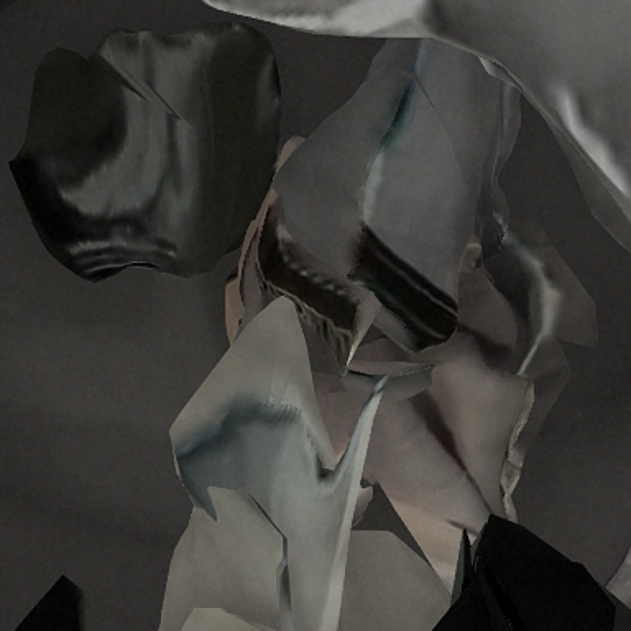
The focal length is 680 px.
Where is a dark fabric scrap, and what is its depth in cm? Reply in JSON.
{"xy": [201, 138], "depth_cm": 13.0}
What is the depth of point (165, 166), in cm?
12.6
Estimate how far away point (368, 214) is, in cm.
12.1
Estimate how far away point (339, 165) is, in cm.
12.1
